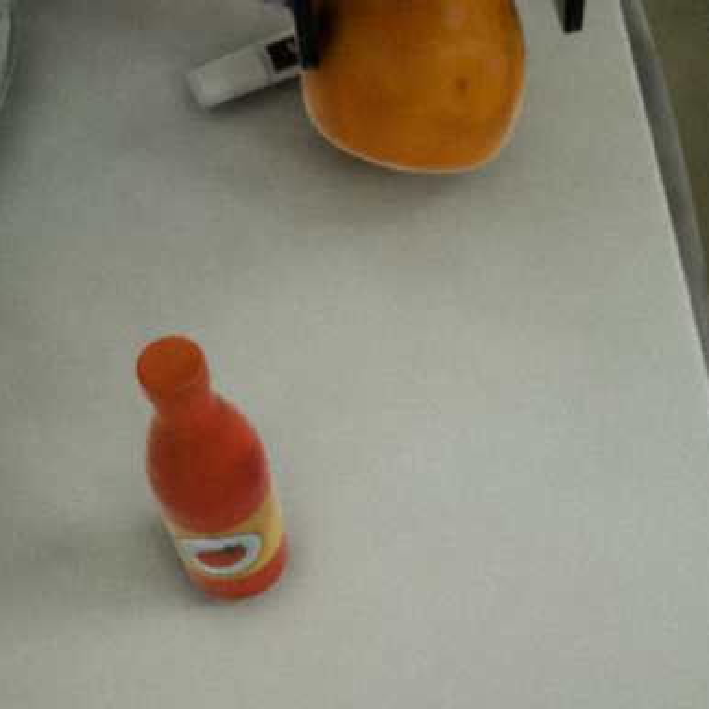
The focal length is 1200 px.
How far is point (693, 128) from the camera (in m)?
1.115
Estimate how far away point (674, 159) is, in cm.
55.5
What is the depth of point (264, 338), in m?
0.414
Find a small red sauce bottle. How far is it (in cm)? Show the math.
Position in the image: (228, 453)
Edges: (162, 514), (272, 477)
Span in the image = sqrt((272 - 162)^2 + (514 - 477)^2) = 116 px
Physical span: about 3.1 cm
Depth = focal length * physical span / span in the image = 1200 * 3.1 / 116 = 32.1 cm
